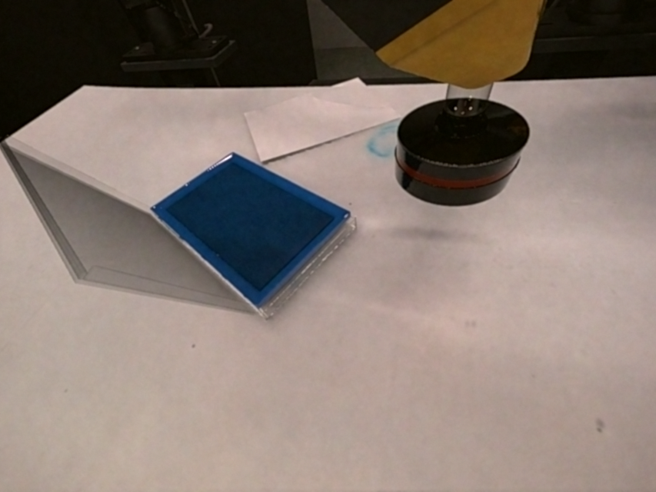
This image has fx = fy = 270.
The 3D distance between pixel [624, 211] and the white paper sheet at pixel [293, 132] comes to 25.8 centimetres.
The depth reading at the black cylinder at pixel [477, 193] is 11.4 centimetres.
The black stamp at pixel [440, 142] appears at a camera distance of 11.2 centimetres.
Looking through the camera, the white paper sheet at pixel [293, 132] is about 26.9 centimetres away.
